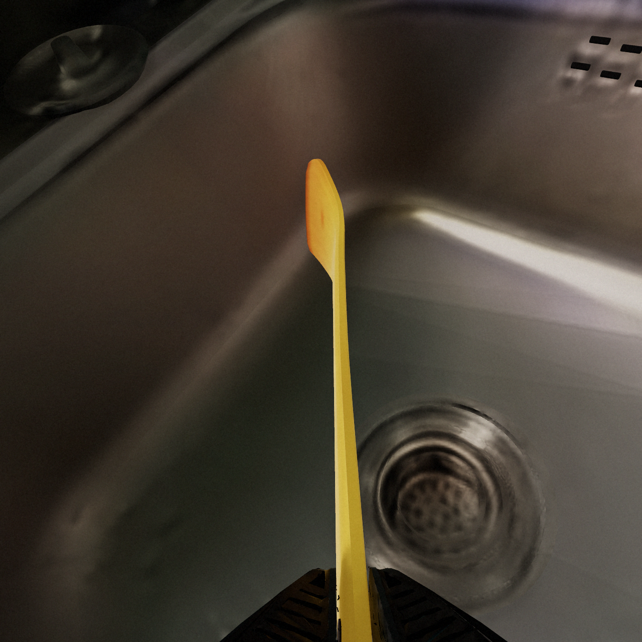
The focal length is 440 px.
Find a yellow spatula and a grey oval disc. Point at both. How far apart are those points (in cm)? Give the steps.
Yellow spatula: pixel (350, 572), depth: about 8.5 cm
Grey oval disc: pixel (97, 75), depth: about 22.2 cm
Offset across the image: about 21.1 cm
Depth offset = 22.2 - 8.5 = 13.7 cm
Total distance = sqrt(offset across the image^2 + depth offset^2) = sqrt(21.1^2 + 13.7^2) = 25.2 cm
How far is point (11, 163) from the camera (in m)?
0.198
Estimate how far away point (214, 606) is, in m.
0.235
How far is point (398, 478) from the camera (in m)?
0.280
